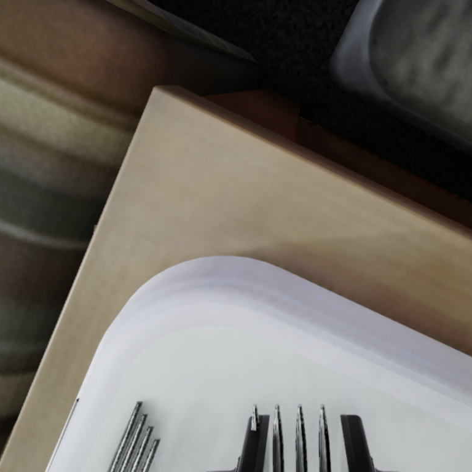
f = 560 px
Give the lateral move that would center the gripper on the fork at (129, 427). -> left: 59 mm
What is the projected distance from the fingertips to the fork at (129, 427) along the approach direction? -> 23 mm
